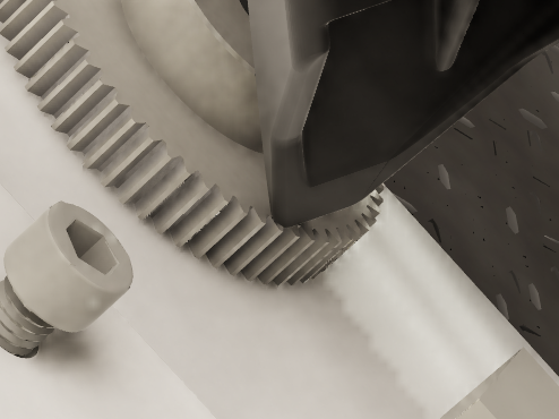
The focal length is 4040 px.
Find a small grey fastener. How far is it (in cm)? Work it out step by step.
Position in the image: (80, 264)
Edge pixels: (11, 242), (90, 326)
Apparent span = sqrt((90 - 11)^2 + (326 - 242)^2) = 115 px
Physical span: about 1.3 cm
Distance from the camera = focal length * physical span / apparent span = 4040 * 1.3 / 115 = 45.7 cm
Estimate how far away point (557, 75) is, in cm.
67.7
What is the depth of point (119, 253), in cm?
45.9
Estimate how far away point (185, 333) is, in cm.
52.0
